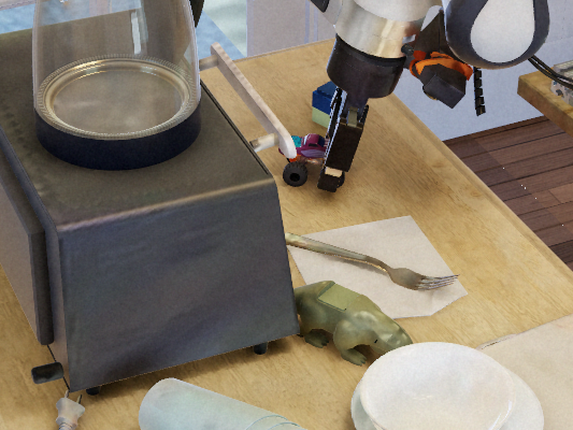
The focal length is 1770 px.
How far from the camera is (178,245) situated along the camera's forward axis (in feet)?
5.114

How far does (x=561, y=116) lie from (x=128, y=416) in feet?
2.578

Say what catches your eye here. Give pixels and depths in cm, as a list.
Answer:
- black toaster oven (149, 272): 156.2 cm
- metal fork (406, 282): 177.7 cm

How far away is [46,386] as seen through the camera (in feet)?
5.395

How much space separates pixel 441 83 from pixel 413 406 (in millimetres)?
360

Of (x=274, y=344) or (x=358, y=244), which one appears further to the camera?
(x=358, y=244)

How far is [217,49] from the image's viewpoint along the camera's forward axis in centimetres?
173.8

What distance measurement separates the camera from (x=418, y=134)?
6.600 feet

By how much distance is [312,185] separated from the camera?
192.5 cm

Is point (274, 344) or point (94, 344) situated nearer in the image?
point (94, 344)

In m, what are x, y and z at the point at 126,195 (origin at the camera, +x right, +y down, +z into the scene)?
(-0.140, -0.017, 1.541)

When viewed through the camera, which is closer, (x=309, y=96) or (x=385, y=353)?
(x=385, y=353)

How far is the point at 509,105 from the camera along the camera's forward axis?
3721 millimetres

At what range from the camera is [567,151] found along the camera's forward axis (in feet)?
12.089

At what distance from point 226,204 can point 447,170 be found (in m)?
0.461

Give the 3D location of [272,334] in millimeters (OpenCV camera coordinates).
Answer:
(-13, 113, 1663)

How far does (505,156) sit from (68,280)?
2236 mm

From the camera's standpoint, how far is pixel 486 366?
63.12 inches
